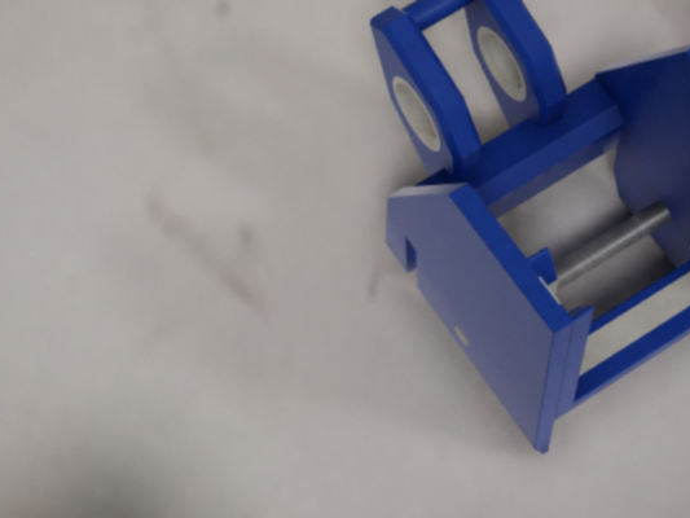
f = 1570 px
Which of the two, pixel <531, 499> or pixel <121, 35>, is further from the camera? Of pixel <531, 499> and pixel <121, 35>, the one sitting further away is pixel <121, 35>.
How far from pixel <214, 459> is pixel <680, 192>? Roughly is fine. The straight-line distance between pixel <680, 192> and pixel <214, 459> is 13 centimeters.
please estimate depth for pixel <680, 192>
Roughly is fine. In camera coordinates, pixel <680, 192> has a depth of 37 centimeters.
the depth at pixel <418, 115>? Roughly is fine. The distance from the camera to pixel <418, 115> is 38 centimeters.
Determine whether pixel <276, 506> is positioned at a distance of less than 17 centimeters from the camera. No.
